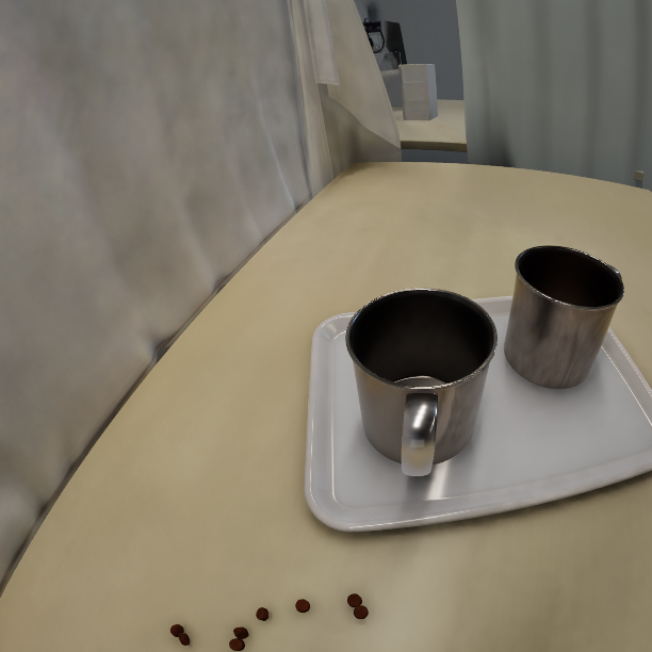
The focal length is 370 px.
<question>What's the spatial distance between the surface at (439,539) and the steel mug at (579,320) in metres?</question>
<answer>0.158m.</answer>
<question>Check which of the surface at (490,169) and the surface at (379,473) is farther from the camera.</question>
<answer>The surface at (490,169).</answer>
<question>Is the separation between the steel mug at (579,320) and the camera under 0.1m?</question>
<answer>Nope.</answer>
<question>What's the camera's distance to the surface at (365,311) in metres?</question>
<answer>0.219m.</answer>
